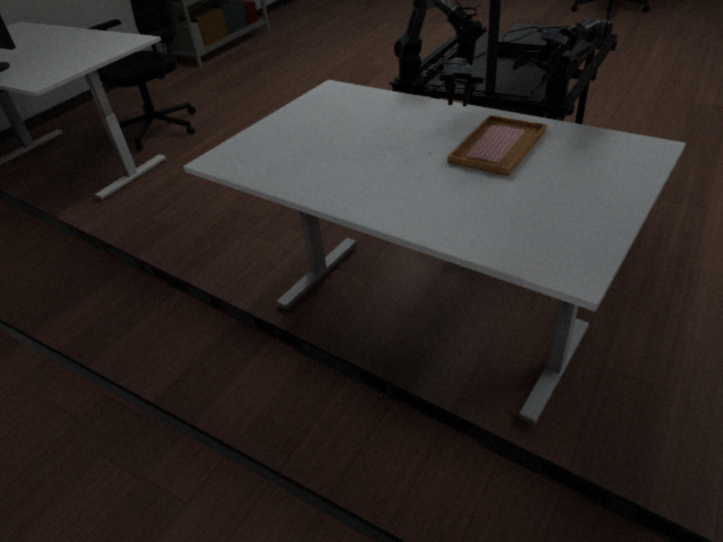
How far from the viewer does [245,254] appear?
2.751 meters

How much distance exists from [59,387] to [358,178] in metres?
1.476

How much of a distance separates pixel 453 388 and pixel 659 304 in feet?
3.063

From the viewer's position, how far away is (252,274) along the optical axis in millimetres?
2623

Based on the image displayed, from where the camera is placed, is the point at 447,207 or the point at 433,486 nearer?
the point at 447,207

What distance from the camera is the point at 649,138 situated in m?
1.774

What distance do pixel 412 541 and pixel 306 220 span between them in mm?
1281

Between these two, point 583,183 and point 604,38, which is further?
point 604,38

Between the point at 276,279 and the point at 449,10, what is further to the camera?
the point at 276,279

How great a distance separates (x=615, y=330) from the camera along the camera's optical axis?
7.105 feet

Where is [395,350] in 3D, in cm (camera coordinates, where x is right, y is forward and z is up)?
(13.4, 218.2, -31.2)

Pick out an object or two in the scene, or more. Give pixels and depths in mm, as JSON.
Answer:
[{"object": "pink striped towel", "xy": [495, 143], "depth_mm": 1811}, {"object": "wooden tray", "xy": [498, 172], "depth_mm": 1686}]

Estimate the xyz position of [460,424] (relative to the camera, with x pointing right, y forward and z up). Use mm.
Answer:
(327, 1854, -508)

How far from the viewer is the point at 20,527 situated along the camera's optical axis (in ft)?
5.722

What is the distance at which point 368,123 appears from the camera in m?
2.043

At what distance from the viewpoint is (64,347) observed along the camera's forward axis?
235.8 centimetres

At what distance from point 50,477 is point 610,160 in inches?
82.52

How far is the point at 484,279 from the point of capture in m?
2.455
